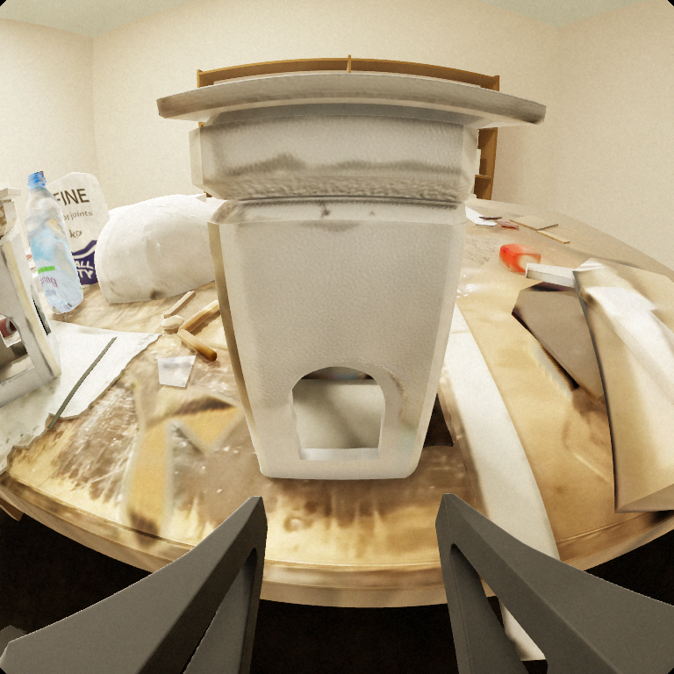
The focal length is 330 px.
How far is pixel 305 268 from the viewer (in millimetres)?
119

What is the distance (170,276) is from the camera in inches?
16.22

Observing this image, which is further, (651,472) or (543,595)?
(651,472)

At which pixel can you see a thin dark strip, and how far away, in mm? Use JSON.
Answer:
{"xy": [57, 416], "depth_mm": 212}

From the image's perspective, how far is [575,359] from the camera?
0.756ft

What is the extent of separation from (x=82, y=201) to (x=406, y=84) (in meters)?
0.61

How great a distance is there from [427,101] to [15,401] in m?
0.42

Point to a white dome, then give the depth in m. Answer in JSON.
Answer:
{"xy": [127, 268], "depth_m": 0.385}

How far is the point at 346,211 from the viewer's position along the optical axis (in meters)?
0.11

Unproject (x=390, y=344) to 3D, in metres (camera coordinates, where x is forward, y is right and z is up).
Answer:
(0.136, 0.023, -0.003)

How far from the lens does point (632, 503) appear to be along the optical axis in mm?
81

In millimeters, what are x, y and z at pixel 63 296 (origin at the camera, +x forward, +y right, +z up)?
(378, -425, 63)

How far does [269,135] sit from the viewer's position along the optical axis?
0.297 ft

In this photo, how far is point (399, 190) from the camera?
0.10m

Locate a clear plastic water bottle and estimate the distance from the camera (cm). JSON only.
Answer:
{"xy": [60, 262], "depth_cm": 35.8}

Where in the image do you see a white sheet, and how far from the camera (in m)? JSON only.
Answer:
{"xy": [80, 342], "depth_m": 0.317}

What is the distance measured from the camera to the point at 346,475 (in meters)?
0.19

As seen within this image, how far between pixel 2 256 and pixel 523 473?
46.4 centimetres

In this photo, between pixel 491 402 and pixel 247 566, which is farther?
pixel 491 402

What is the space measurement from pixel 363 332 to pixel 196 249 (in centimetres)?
38.8

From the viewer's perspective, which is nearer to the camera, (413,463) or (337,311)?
(337,311)
